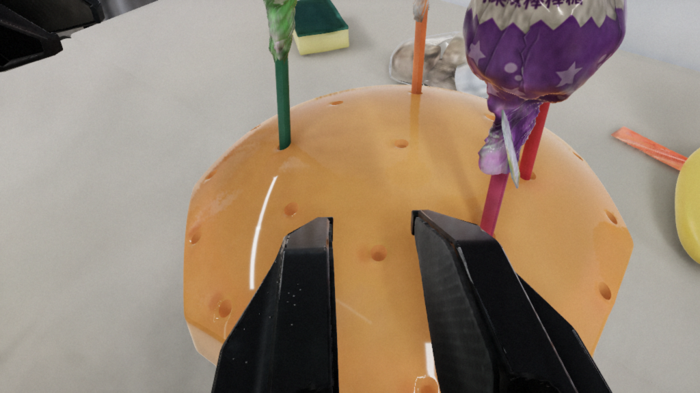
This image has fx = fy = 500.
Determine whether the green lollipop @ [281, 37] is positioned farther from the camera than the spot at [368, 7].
No.
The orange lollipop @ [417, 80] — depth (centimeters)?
Estimated at 17.5 cm.
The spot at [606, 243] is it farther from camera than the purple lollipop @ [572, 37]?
Yes.
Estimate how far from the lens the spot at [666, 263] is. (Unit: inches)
Approximately 15.3 in.
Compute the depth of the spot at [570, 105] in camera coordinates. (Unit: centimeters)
That's 54.3 cm.
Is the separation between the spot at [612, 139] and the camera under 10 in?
No.
